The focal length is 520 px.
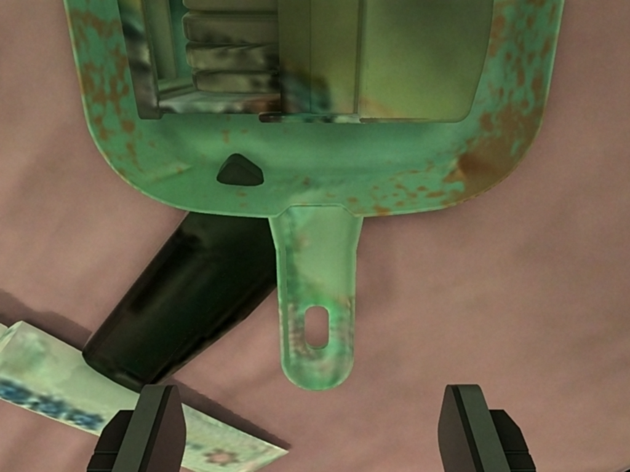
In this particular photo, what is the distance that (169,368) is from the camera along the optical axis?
0.248 m

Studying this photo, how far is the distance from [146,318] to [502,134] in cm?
16.6

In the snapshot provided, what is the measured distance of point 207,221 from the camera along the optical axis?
0.204 meters

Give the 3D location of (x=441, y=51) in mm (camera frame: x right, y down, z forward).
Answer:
(36, -53, 149)

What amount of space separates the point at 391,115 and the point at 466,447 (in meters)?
0.097

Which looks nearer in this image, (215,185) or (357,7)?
(357,7)

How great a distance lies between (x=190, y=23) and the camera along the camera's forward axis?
152 mm

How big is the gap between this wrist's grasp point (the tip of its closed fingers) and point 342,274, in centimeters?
8.0

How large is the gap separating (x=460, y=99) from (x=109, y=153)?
11.5 centimetres

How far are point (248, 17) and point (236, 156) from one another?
0.057 meters

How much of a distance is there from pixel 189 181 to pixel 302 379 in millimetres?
92

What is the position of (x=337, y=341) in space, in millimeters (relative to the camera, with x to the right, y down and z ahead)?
(9, 43, 210)

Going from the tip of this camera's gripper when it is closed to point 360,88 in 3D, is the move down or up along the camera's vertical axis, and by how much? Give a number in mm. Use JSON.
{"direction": "up", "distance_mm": 87}

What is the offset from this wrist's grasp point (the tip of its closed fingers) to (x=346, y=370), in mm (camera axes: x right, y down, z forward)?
(13, 12, 86)

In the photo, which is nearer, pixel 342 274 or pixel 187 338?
pixel 342 274

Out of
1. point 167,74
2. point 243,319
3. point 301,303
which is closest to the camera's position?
point 167,74

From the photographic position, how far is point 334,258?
0.643 ft

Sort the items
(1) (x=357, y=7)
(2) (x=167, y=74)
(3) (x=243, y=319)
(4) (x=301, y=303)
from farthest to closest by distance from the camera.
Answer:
(3) (x=243, y=319) → (4) (x=301, y=303) → (2) (x=167, y=74) → (1) (x=357, y=7)

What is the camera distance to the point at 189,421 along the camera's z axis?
27.2 centimetres

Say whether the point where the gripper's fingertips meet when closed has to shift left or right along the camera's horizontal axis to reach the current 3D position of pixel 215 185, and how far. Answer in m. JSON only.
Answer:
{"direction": "left", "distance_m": 0.037}

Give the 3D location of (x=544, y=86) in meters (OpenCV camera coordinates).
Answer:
(0.073, -0.047, 0.164)

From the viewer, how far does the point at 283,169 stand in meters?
0.205

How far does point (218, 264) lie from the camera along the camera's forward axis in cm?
21.5

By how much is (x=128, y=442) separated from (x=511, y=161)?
0.467ft

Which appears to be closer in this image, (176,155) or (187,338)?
(176,155)

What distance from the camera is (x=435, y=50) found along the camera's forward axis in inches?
5.86

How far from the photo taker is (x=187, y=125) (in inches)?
7.75
